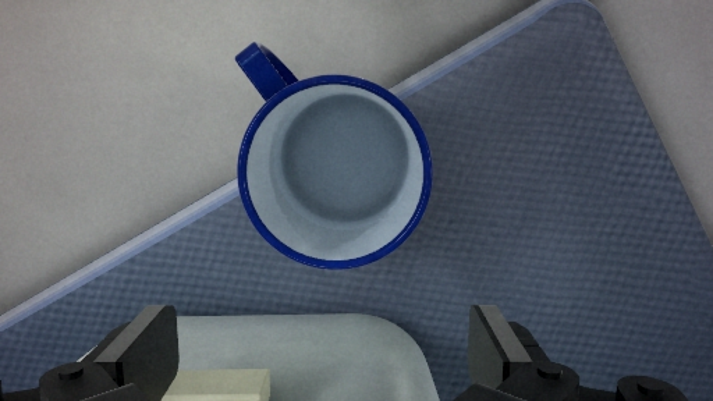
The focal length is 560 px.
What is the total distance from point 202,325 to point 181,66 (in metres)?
0.141

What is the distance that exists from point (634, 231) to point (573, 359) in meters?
0.079

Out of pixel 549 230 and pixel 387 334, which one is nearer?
pixel 387 334

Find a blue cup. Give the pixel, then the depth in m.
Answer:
(309, 183), 0.294 m

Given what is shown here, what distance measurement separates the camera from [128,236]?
325mm

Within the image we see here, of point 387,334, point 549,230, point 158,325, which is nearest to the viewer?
point 158,325

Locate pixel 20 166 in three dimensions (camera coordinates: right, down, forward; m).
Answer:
(-0.192, -0.019, 0.318)

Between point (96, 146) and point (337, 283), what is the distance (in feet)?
0.513

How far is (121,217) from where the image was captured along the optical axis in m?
0.323

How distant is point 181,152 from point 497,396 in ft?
0.843

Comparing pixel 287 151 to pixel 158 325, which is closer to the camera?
pixel 158 325

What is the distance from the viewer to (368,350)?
0.842 feet

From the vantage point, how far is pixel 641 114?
0.291 metres

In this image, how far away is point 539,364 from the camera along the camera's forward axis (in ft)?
0.390

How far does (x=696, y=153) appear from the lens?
0.314m

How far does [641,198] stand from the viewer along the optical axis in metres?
0.297

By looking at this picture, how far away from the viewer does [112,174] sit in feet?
1.046

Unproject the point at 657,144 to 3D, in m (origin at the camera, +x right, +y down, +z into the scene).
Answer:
(0.159, -0.030, 0.294)
